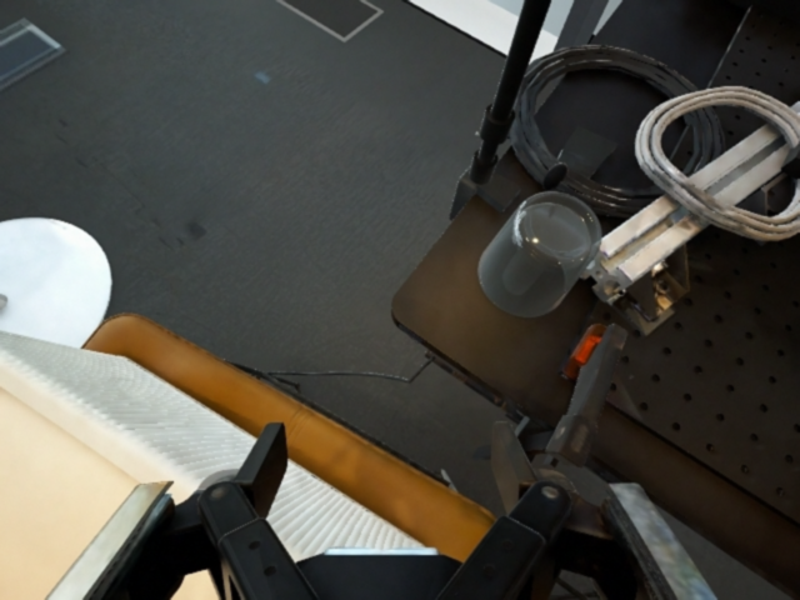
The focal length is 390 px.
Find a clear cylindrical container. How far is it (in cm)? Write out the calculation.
Position in the image: (543, 275)
Edges: (499, 307), (579, 200)
Size in pixels = √((579 - 499)² + (307 - 200)²) = 134 px
Actual size ≈ 9.8 cm
Distance = focal length × actual size / size in pixels = 390 × 9.8 / 134 = 28.5 cm
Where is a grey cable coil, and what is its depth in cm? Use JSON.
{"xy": [685, 195], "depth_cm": 29.8}
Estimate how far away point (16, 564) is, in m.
0.195
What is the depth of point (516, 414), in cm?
91.5
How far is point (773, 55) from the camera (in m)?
0.439
